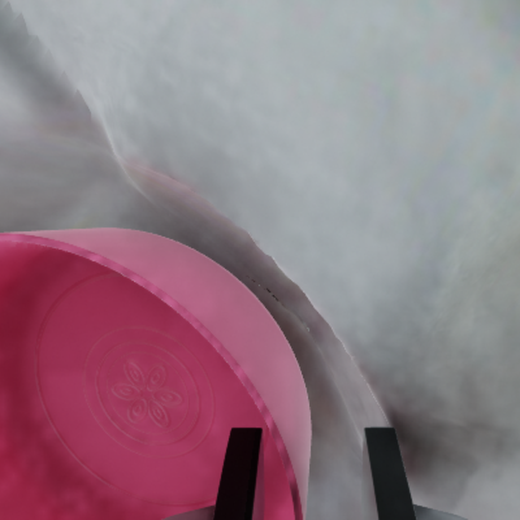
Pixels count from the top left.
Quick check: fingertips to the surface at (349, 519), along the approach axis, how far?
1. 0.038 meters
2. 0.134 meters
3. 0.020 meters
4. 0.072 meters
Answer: 1
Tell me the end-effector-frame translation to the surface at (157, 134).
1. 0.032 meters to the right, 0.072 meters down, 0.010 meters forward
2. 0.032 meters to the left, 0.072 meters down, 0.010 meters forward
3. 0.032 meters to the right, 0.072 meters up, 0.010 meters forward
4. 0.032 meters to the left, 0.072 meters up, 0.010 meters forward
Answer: 4
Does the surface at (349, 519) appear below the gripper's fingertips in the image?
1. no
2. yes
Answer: 2
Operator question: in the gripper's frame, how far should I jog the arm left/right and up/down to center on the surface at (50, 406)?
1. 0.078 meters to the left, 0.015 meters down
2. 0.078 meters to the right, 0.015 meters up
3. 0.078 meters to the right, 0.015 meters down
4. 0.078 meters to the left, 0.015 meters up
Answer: 1
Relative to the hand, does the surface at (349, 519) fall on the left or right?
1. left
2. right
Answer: 2
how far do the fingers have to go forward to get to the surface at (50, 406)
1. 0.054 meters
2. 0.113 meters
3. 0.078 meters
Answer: 1
